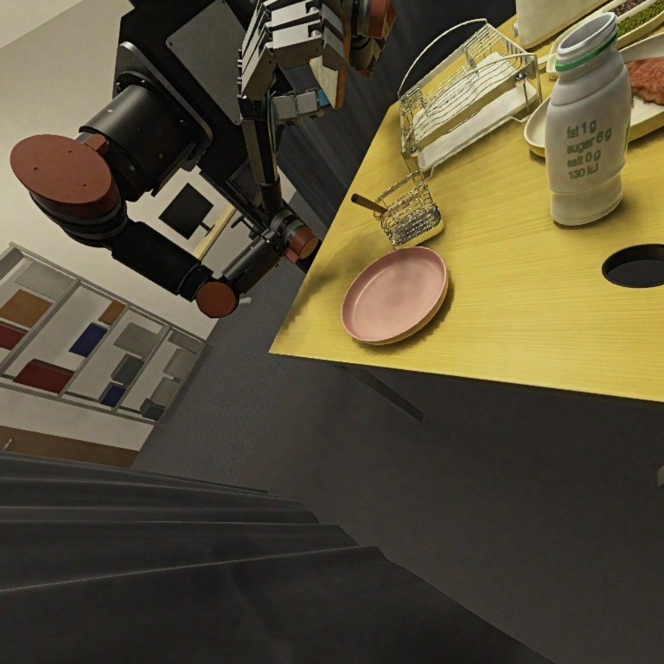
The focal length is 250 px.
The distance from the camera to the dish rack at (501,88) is 19 in.
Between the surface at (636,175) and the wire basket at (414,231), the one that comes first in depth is the surface at (636,175).
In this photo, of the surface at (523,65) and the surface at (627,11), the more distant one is the surface at (523,65).
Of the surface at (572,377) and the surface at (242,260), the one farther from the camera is the surface at (242,260).
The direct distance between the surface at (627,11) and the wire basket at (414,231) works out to 21 in.
